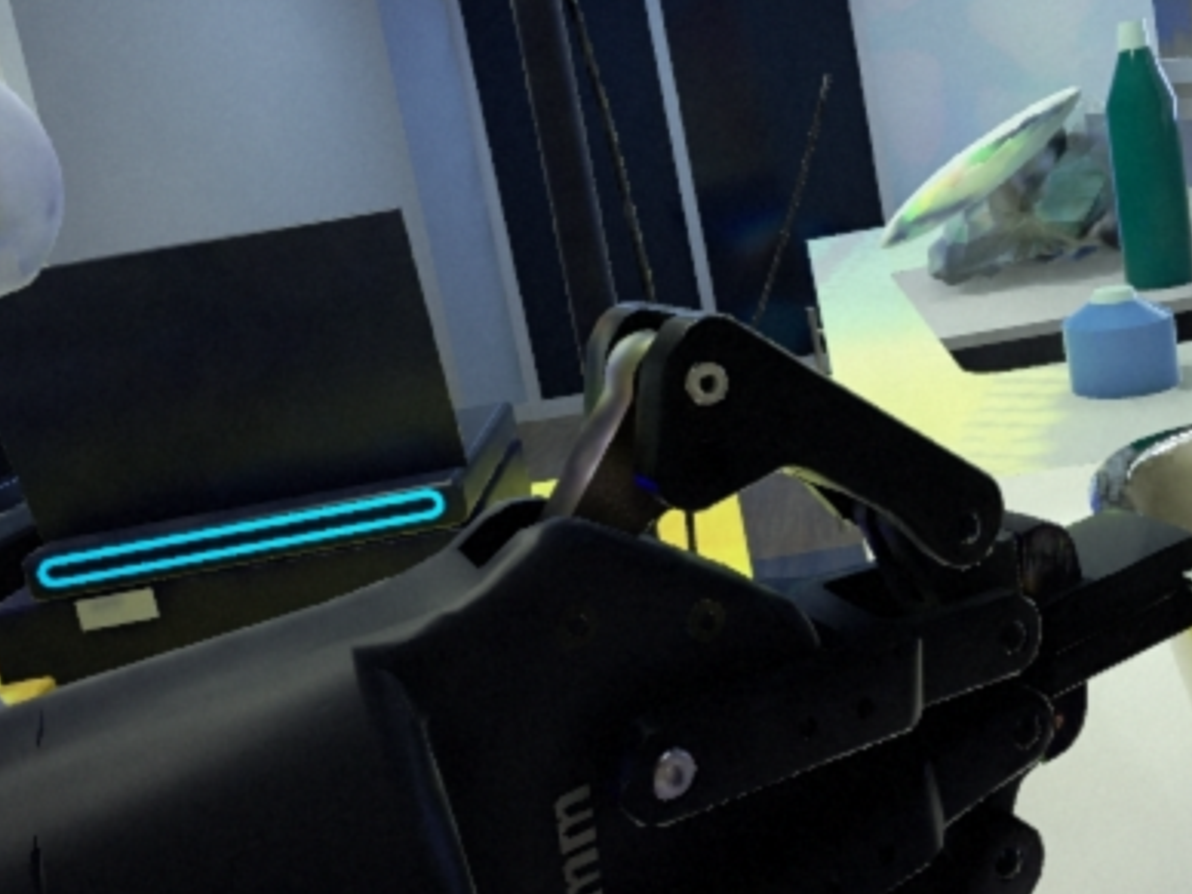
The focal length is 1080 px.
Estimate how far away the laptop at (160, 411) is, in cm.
83.2
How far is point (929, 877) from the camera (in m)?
0.17
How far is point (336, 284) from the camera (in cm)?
82.9
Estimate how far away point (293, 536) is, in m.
0.85
